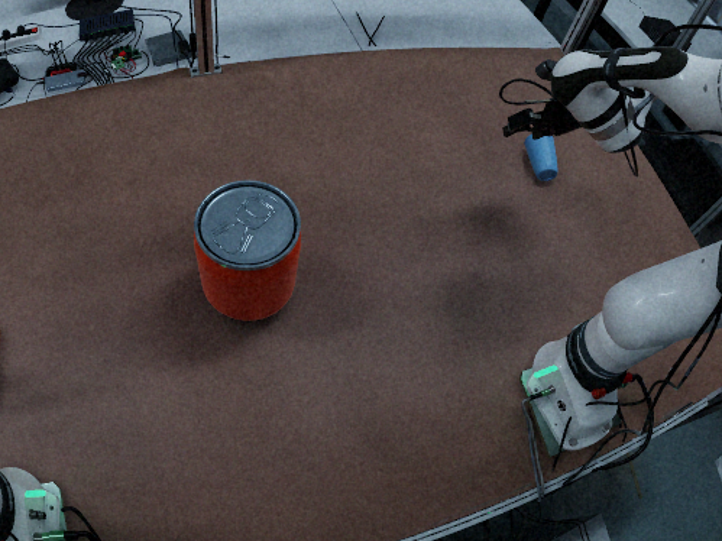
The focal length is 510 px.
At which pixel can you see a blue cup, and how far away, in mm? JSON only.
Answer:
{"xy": [538, 158], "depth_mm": 1212}

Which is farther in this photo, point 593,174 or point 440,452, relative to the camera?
point 593,174

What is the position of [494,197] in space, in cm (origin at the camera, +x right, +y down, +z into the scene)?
(31.7, -17.2, 118.6)

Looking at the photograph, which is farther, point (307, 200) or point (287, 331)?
point (307, 200)

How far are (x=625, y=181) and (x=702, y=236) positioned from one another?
1.245 m

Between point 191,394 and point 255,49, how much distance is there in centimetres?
96.5

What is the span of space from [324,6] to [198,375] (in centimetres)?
122.2

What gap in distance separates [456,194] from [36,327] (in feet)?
3.081

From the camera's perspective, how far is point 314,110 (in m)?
1.224

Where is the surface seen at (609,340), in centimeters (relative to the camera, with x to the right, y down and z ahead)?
(40.6, 11.1, 76.5)

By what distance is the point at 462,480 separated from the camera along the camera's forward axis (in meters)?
0.848

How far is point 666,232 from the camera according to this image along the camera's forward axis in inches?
49.70

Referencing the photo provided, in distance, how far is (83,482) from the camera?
2.356ft

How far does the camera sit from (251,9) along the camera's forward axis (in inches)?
56.17

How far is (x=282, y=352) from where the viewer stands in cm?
90.6

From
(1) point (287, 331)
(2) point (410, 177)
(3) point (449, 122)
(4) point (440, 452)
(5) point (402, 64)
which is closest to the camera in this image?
(4) point (440, 452)

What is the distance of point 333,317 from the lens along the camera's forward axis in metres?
0.959

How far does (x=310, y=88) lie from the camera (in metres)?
1.263

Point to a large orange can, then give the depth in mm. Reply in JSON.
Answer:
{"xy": [262, 248], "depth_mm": 771}
